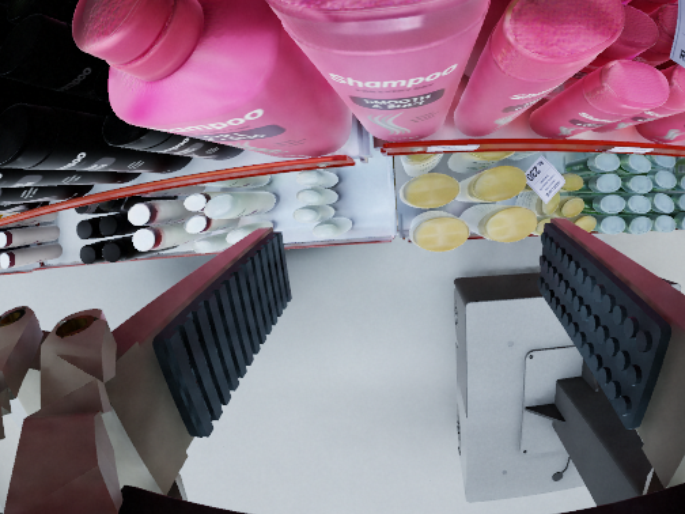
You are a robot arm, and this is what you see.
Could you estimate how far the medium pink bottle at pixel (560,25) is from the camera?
About 10.0 cm.
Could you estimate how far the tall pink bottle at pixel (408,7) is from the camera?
About 7.4 cm.
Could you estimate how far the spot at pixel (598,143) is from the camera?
About 23.3 cm.
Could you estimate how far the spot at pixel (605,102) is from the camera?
About 15.0 cm.
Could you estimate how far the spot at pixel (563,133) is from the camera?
About 23.6 cm.
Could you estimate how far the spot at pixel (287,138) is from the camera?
About 20.6 cm.
